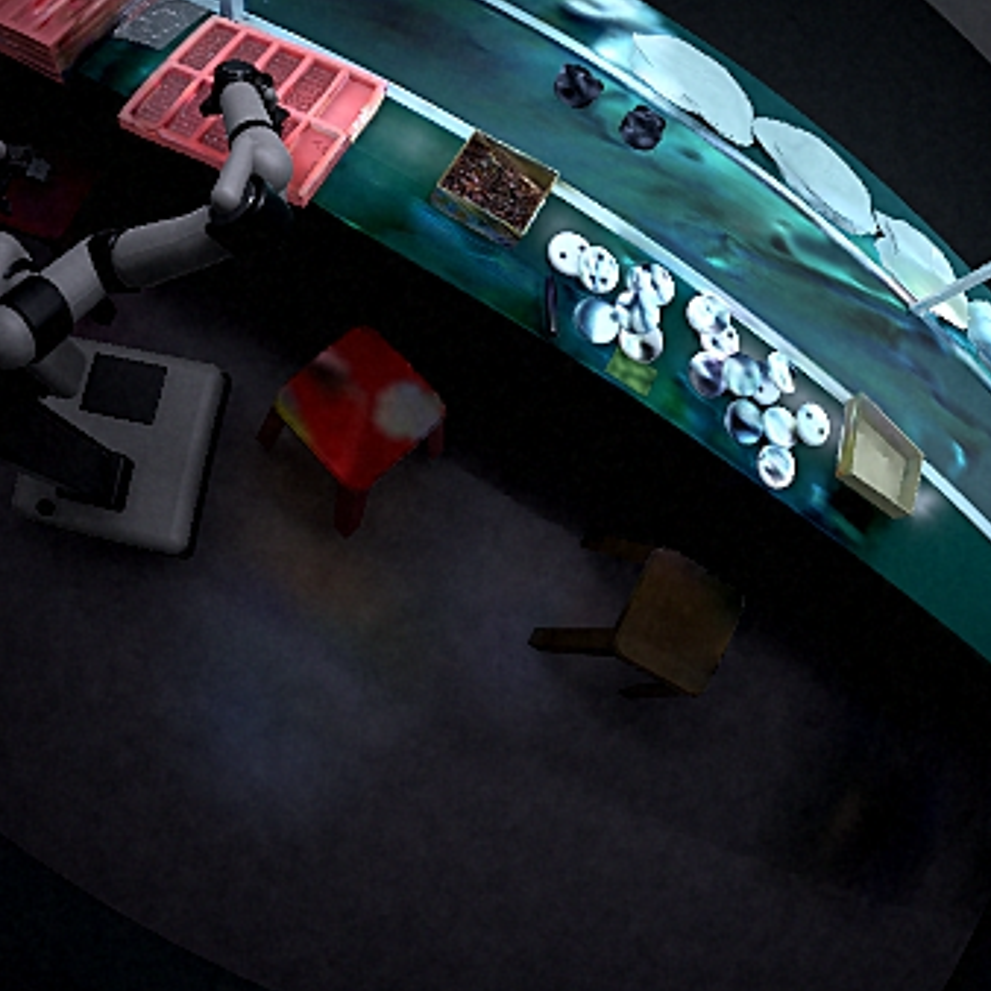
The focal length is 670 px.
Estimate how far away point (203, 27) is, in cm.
109.4
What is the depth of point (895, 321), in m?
1.36
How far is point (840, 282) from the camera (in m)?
1.34
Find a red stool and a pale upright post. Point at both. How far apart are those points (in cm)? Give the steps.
Red stool: at (379, 397), depth: about 138.8 cm
Pale upright post: at (230, 1), depth: about 108.6 cm
Difference across the image: about 83.8 cm
Depth difference = 138.8 - 108.6 = 30.2 cm
Straight-line distance = sqrt(difference across the image^2 + depth difference^2) = sqrt(83.8^2 + 30.2^2) = 89.1 cm
